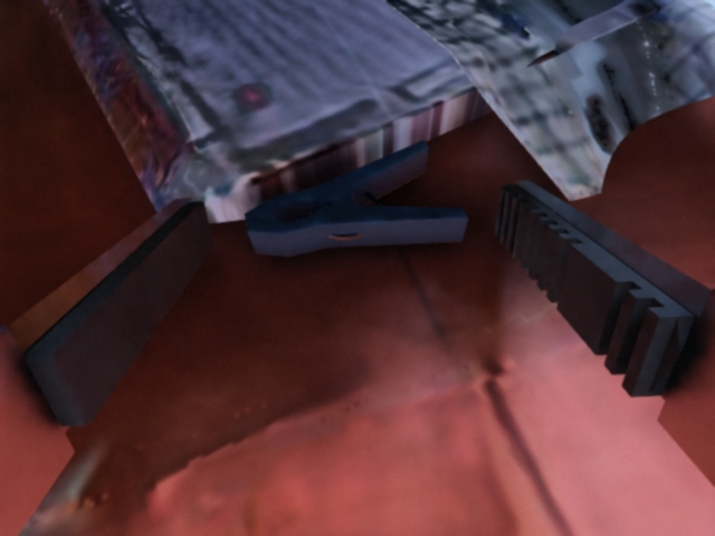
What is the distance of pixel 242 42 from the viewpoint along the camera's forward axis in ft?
0.47

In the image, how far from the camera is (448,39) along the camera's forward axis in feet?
0.42

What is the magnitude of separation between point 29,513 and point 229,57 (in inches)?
5.34

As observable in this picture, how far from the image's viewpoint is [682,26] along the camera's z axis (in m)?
0.14

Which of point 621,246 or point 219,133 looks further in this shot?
point 219,133

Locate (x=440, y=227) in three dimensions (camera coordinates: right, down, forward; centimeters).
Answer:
(2.0, -1.0, 10.0)

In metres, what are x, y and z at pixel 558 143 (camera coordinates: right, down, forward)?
(0.058, -0.036, 0.117)

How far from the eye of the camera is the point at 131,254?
2.62 inches

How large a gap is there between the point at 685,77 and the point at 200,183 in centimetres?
15.9

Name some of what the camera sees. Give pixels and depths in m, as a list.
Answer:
- blue clothes peg (316, 209): 0.104 m

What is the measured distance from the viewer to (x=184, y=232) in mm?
81

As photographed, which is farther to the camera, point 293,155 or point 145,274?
point 293,155

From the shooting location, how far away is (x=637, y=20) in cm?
14.1

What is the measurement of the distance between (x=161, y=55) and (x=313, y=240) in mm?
96

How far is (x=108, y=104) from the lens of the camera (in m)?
0.14

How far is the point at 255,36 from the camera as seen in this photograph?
14.4cm

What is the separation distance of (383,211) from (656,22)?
0.13m

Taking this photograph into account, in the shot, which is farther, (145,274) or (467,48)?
(467,48)
